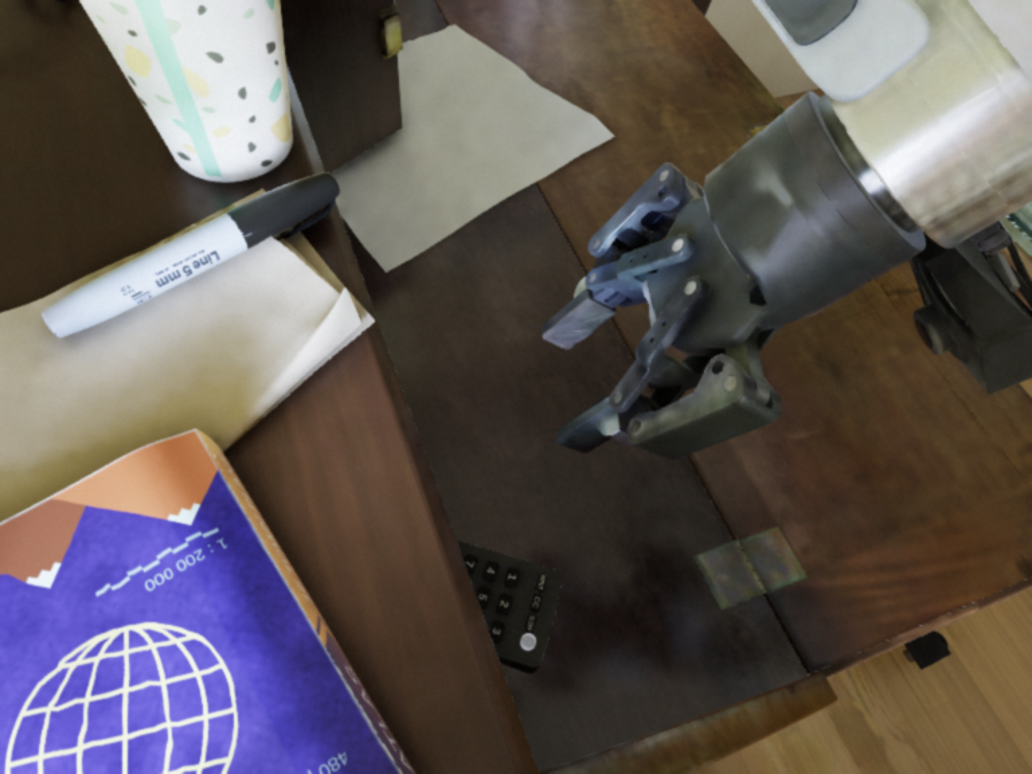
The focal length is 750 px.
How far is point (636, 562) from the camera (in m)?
0.547
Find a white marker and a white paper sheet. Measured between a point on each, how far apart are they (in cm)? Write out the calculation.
White marker: at (126, 294), depth ≈ 31.2 cm
White paper sheet: at (430, 175), depth ≈ 74.9 cm
Gap in the image plane ≈ 19.0 cm
Depth gap = 74.9 - 31.2 = 43.7 cm
Total distance = √(gap in the image plane² + depth gap²) = √(19.0² + 43.7²) = 47.7 cm
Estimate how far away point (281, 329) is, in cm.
31.9
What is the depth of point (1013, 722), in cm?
129.2
